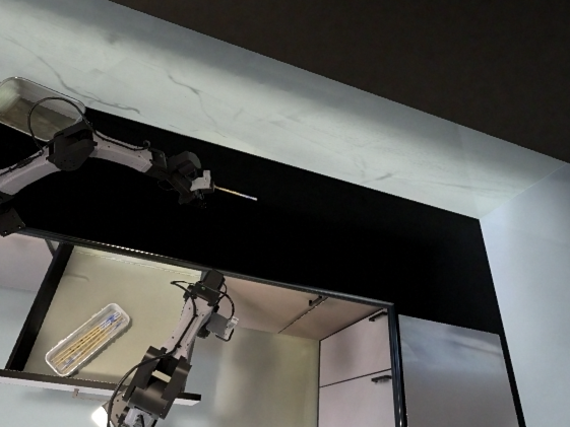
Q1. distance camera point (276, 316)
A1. Approx. 1.80 m

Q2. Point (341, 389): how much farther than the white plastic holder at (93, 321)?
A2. Approx. 0.51 m

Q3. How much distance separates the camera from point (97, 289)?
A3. Approx. 1.32 m

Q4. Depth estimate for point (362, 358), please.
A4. Approx. 1.65 m

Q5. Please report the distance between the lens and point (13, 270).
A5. Approx. 1.54 m

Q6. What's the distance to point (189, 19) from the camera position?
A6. Approx. 0.84 m

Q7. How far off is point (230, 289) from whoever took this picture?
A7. Approx. 1.54 m

